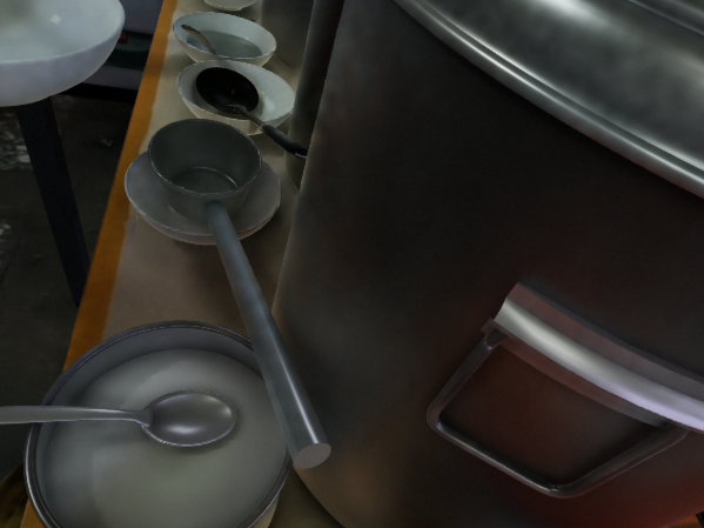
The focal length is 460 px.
**Question:** depth of the black ladle located at <222, 84>
**Answer:** 73.6cm

**Question:** Find the depth of the white bowl located at <248, 34>.
**Answer:** 86.6cm

**Question:** From this vantage point, how far off is the metal spoon located at <205, 409>?
**Answer:** 33.7cm

**Question:** please estimate depth for the long steel ladle located at <222, 169>
**Answer:** 59.5cm

**Question:** what depth is the spot at pixel <162, 272> at
**Answer:** 49.9cm

**Question:** Tell me if the spot at pixel <609, 185> is farther away than the spot at pixel <29, 348>. Reply YES or NO.
**Answer:** NO

**Question:** camera to the spot at pixel <340, 320> distance pls
**Answer:** 26.6cm

**Question:** The spot at pixel <543, 100> or the spot at pixel <55, 42>: which one is nearer the camera?
**Answer:** the spot at pixel <543, 100>

